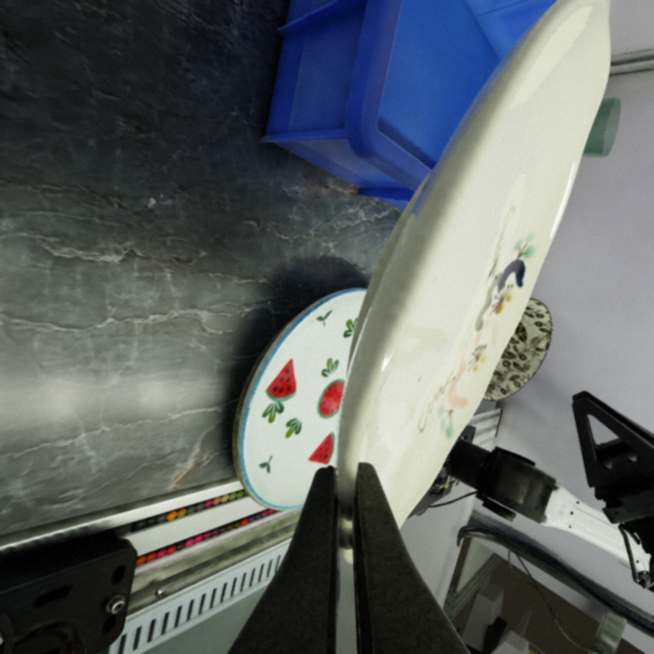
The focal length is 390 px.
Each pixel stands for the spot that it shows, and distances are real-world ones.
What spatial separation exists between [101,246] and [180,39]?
12.2 centimetres

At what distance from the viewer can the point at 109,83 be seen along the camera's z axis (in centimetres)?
19.4

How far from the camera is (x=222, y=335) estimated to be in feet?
0.920

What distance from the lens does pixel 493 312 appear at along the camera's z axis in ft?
0.728

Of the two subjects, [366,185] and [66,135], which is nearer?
[66,135]

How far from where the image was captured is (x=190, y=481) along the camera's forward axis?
0.291 meters

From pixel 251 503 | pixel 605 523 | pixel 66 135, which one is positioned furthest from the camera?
pixel 605 523

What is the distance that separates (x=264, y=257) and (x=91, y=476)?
181mm

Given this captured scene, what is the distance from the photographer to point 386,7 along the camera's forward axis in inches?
7.19

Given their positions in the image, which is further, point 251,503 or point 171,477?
point 251,503

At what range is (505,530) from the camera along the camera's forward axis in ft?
2.835

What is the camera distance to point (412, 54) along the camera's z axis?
0.347 m

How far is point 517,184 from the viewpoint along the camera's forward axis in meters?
0.162

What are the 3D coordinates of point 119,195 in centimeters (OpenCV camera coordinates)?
(-11.2, -7.1, 21.0)

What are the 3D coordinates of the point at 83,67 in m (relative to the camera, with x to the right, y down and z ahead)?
(-0.117, -0.124, 0.185)

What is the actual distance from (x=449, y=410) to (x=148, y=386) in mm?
186
